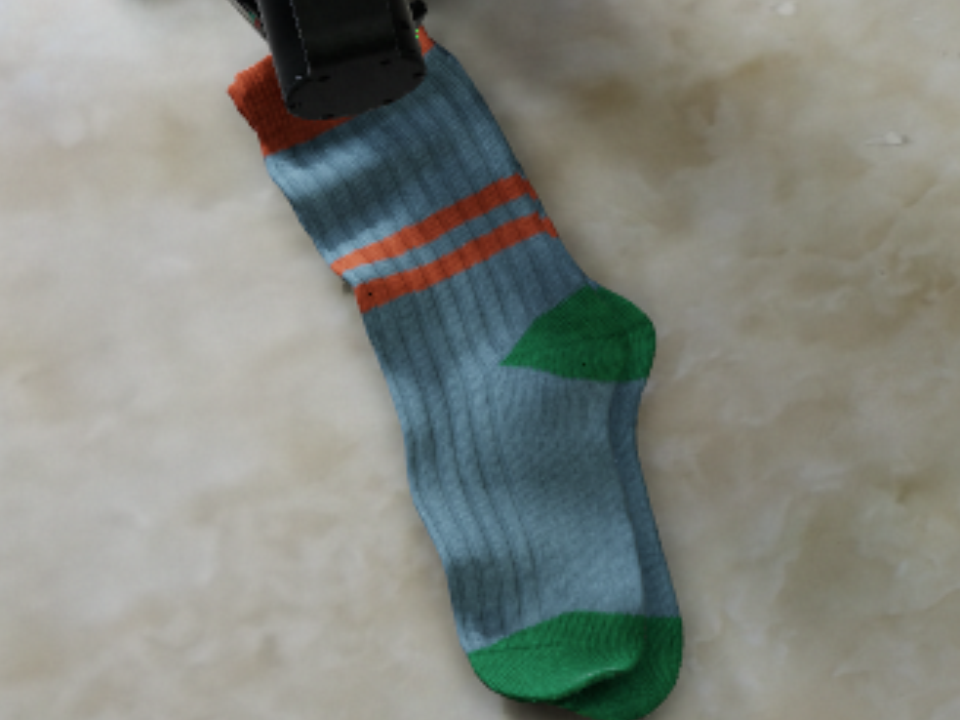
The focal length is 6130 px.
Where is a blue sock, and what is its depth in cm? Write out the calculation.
Location: (460, 338)
Edge pixels: (389, 387), (602, 300)
Span in the image = √((602 - 389)² + (387 - 300)²) = 230 px
Real span ≈ 9.5 cm
Depth = focal length · real span / span in the image = 6130 · 9.5 / 230 = 253.2 cm
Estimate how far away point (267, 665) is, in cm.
249.4
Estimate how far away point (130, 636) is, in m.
2.50
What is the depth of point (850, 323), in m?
2.53
